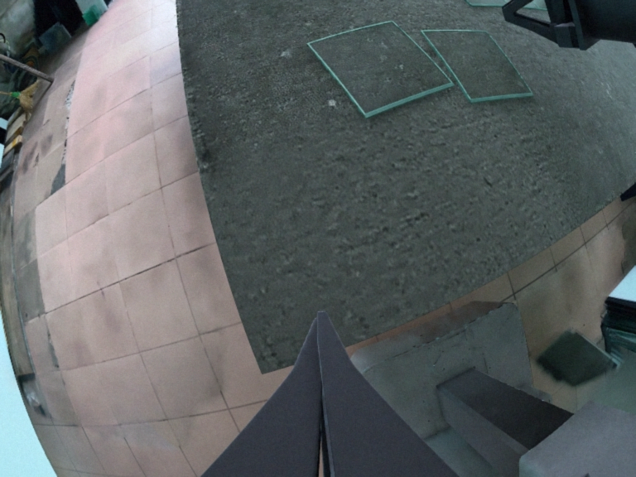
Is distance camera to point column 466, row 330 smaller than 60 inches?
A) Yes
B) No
A
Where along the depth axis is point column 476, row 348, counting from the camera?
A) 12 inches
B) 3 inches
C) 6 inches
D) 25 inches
D
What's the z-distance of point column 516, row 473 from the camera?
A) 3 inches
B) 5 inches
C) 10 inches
C
